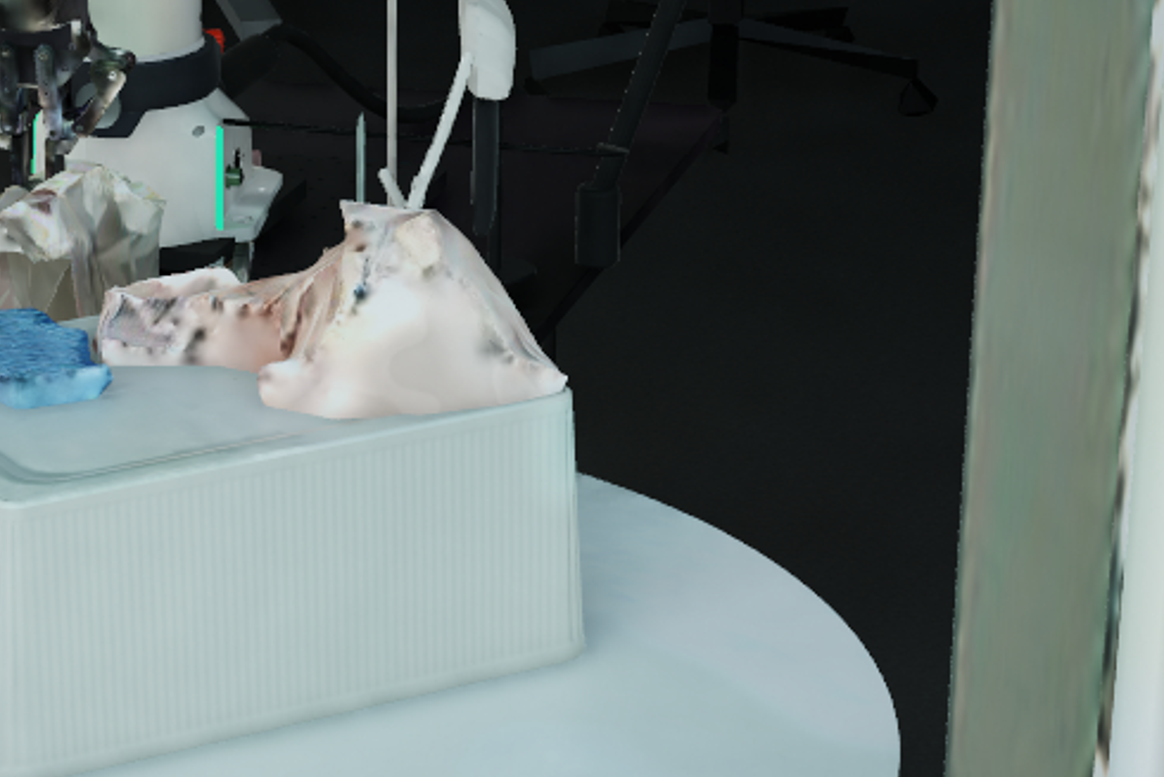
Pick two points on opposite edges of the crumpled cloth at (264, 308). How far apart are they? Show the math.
Real size ≈ 25.0 cm
Endpoints: (102, 308), (517, 308)
Size in pixels = 517 − 102 = 415 px
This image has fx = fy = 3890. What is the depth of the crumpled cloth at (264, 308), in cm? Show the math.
Depth = focal length × real size / size in pixels = 3890 × 25.0 / 415 = 234.3 cm
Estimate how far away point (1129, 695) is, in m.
1.426
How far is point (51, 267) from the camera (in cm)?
251.3
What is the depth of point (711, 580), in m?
2.336
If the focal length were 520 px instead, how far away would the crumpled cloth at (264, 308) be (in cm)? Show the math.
Depth = focal length × real size / size in pixels = 520 × 25.0 / 415 = 31.3 cm
